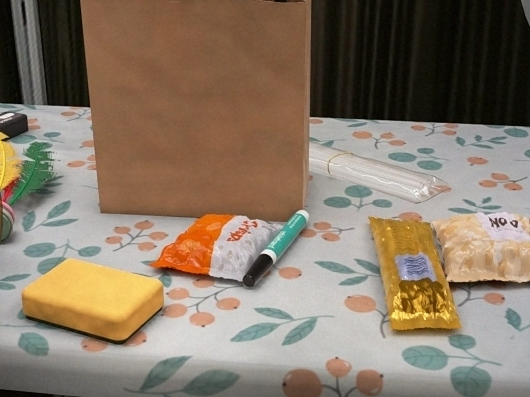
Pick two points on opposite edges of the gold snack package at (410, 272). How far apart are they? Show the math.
Physical size ≈ 5.3 cm
Endpoints: (381, 278), (441, 266)
Size in the image = sqrt((441 - 381)^2 + (278 - 266)^2) = 61 px
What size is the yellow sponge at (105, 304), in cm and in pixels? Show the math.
Physical size ≈ 10.5 cm
Endpoints: (28, 285), (154, 316)
Size in the image = sqrt((154 - 28)^2 + (316 - 285)^2) = 130 px
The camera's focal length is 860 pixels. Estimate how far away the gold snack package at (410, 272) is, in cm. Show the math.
Distance = focal length * physical size / size in the image = 860 * 5.3 / 61 = 74.7 cm
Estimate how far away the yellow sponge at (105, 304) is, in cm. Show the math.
Distance = focal length * physical size / size in the image = 860 * 10.5 / 130 = 69.5 cm
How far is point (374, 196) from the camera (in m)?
0.944
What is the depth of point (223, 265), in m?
0.768
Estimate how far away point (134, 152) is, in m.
0.873
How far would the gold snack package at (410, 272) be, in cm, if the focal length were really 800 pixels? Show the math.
Distance = focal length * physical size / size in the image = 800 * 5.3 / 61 = 69.5 cm
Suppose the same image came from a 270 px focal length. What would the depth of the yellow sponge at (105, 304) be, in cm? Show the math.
Distance = focal length * physical size / size in the image = 270 * 10.5 / 130 = 21.8 cm
